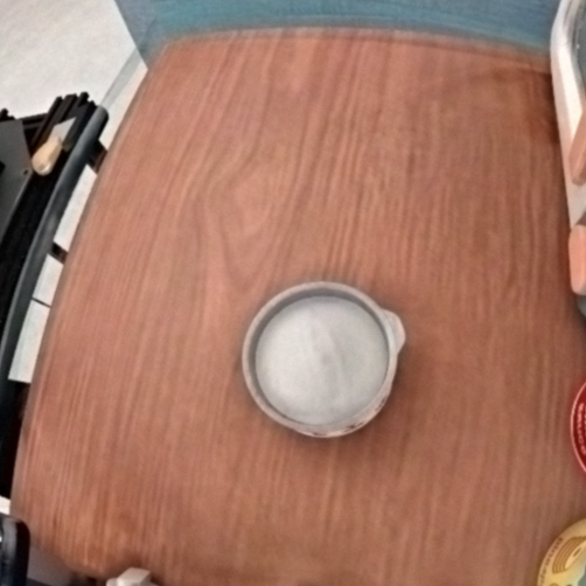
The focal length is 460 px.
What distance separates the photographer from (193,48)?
1.119ft

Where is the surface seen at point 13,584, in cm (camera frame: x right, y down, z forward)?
(-15.3, 14.1, 17.8)

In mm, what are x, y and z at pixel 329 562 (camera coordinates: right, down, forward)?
(16, 123, 188)

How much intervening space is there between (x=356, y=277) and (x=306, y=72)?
6.48 inches

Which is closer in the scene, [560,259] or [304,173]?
[560,259]

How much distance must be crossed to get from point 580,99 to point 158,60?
30.7cm

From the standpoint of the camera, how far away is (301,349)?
0.20 meters

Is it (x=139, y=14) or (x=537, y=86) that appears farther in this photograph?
(x=139, y=14)

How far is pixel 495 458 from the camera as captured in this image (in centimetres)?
19.3

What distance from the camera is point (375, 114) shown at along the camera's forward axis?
0.28 metres

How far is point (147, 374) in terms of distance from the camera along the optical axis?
0.785ft

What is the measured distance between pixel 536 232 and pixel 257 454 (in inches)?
7.53

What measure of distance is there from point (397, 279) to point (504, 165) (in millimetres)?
103

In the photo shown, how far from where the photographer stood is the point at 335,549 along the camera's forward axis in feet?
0.62

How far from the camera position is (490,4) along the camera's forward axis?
0.34 meters

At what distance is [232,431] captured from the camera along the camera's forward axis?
22.0cm

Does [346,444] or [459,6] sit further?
[459,6]
